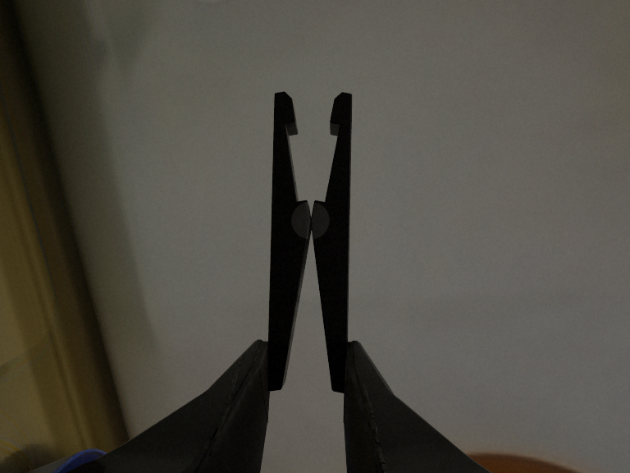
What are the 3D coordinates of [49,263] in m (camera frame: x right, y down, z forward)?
(-0.142, 0.014, 0.329)

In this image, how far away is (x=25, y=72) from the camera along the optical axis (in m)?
0.329

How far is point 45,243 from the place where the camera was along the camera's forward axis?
328mm

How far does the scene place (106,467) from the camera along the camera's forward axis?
0.248ft

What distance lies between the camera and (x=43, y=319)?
1.053ft

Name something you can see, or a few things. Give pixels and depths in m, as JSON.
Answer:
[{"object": "black peg", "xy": [294, 252], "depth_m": 0.145}]

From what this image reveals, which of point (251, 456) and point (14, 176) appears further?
point (14, 176)

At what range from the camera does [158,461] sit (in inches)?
3.09

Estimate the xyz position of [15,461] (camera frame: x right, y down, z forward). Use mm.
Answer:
(-144, 108, 295)

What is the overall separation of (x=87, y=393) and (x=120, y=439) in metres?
0.041

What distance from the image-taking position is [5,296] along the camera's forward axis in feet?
0.985

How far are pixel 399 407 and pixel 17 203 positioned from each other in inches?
10.81

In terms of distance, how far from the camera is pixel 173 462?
0.078 metres

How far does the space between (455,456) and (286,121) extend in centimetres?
9.1

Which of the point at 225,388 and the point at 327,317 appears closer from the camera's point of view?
the point at 225,388

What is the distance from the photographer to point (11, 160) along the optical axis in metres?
0.313

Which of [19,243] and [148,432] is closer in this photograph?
[148,432]

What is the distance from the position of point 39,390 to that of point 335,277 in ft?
0.767
